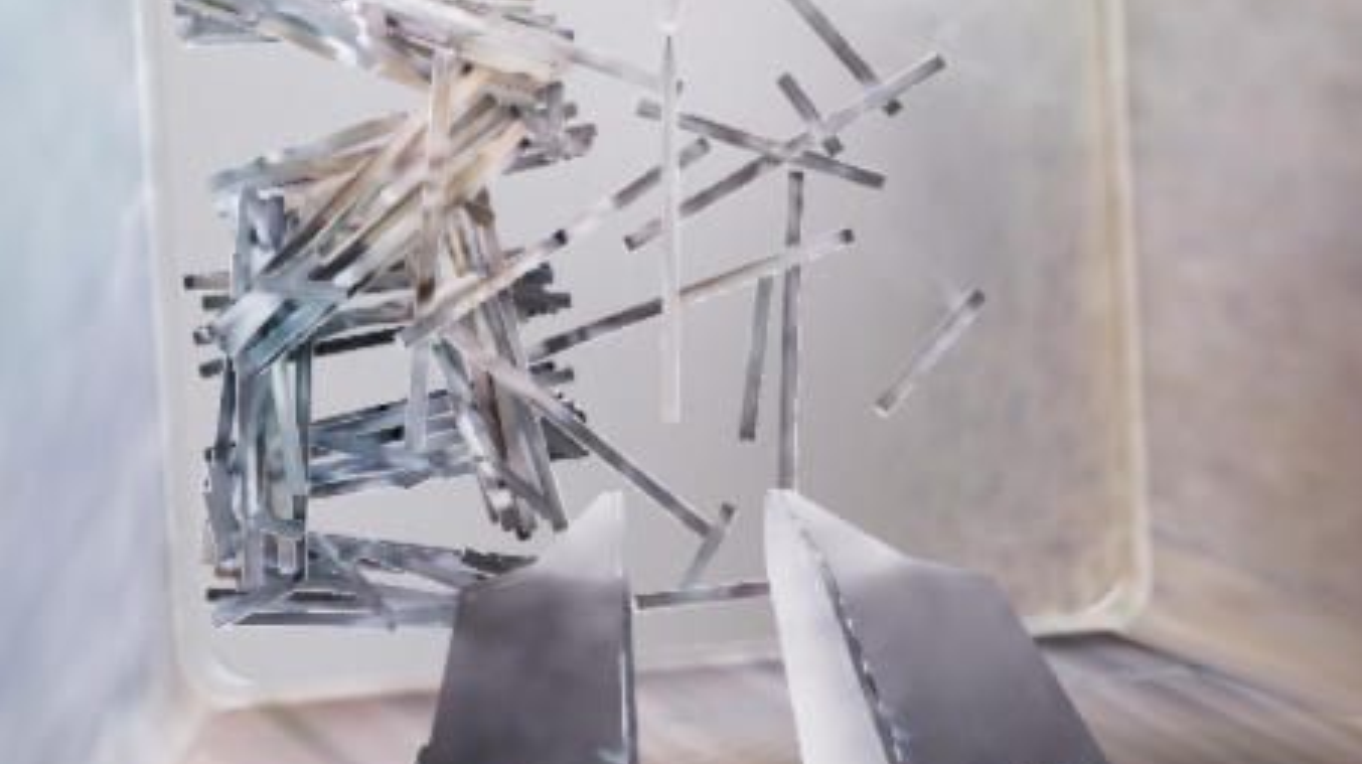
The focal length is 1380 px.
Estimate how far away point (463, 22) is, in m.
0.213
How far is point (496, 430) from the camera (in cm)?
22.1
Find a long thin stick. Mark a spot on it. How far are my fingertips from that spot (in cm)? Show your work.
Where the fingertips would meet: at (693, 515), depth ~ 13.3 cm
Long thin stick: at (418, 330), depth ~ 21.1 cm
Ahead = object depth - fingertip depth = 21.1 - 13.3 = 7.8 cm
Right of the fingertips ~ -3.5 cm
Down from the fingertips ~ -2.3 cm
Distance = sqrt(ahead**2 + right**2 + down**2) = sqrt(7.8**2 + (-3.5)**2 + (-2.3)**2) = 8.9 cm
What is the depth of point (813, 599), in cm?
10.2
